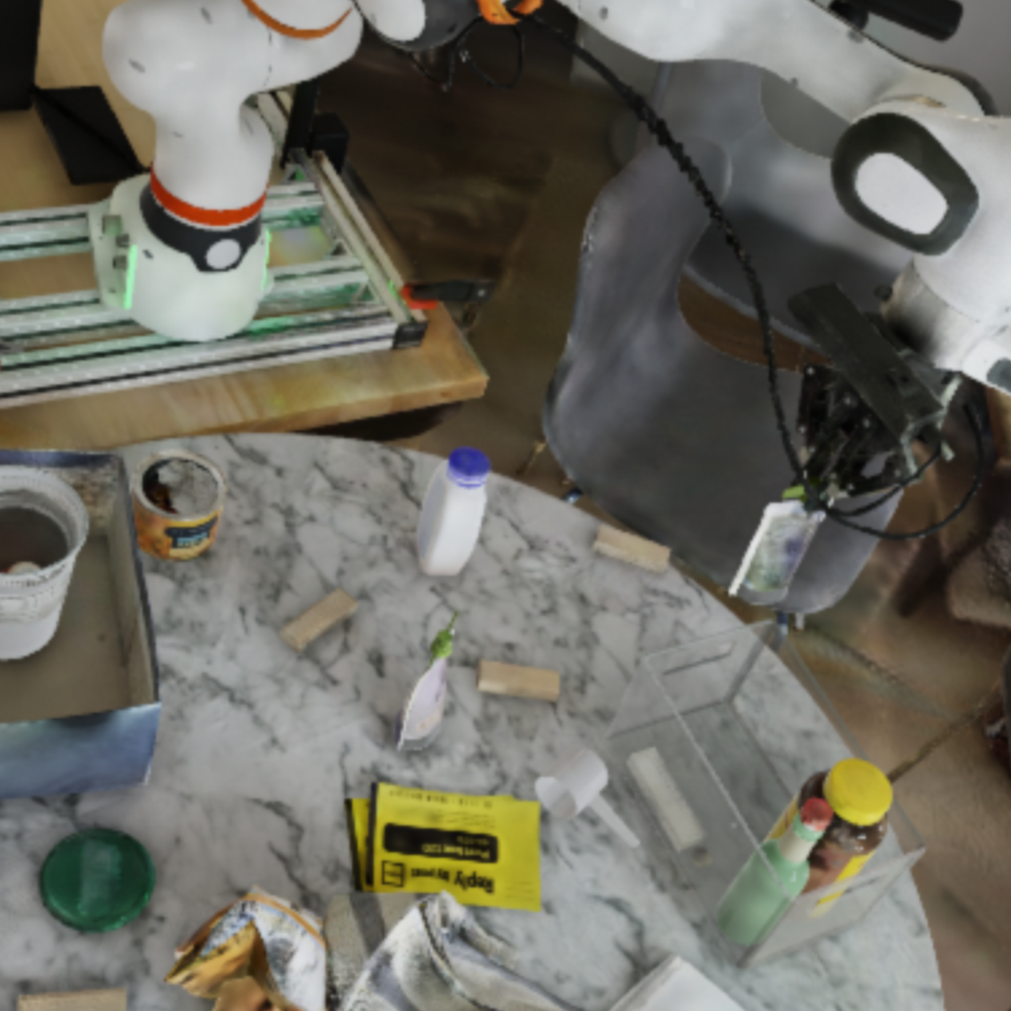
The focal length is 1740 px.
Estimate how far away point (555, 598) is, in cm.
170.3
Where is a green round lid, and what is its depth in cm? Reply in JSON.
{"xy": [76, 891], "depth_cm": 134.8}
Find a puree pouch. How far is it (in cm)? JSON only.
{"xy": [431, 686], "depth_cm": 148.9}
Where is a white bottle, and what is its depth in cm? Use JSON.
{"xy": [436, 531], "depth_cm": 162.6}
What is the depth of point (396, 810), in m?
1.483
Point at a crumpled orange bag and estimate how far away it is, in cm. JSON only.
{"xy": [286, 945], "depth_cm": 129.5}
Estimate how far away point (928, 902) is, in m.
2.504
